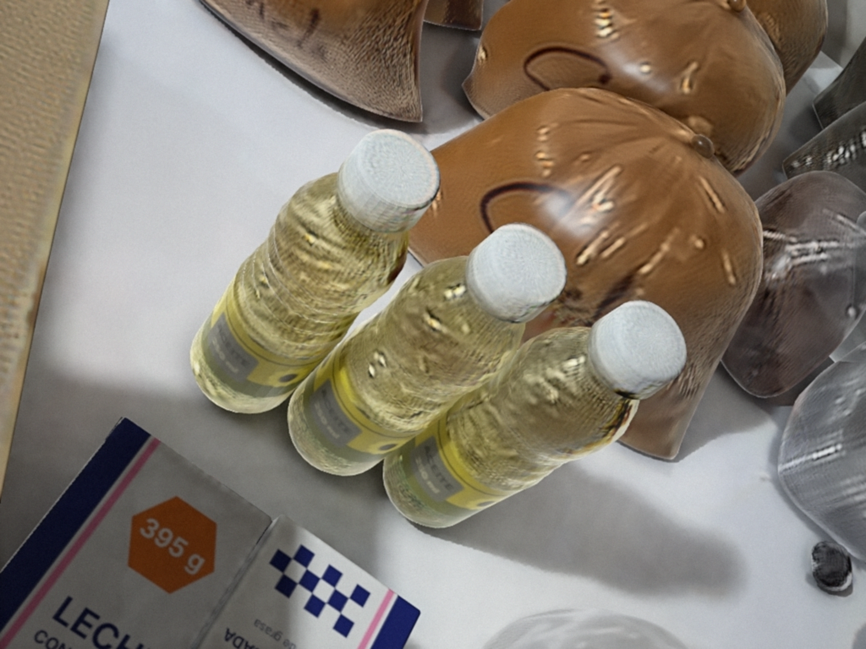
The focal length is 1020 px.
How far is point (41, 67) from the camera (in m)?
0.234
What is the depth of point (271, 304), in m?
0.367
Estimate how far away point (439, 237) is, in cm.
49.4
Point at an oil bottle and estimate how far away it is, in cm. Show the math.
Pixel: (400, 351)
Endpoints: (358, 325), (439, 419)
Size in pixels = √((439 - 358)² + (419 - 325)²) = 124 px
Actual size ≈ 4.8 cm
Depth = focal length · actual size / size in pixels = 1020 · 4.8 / 124 = 39.5 cm
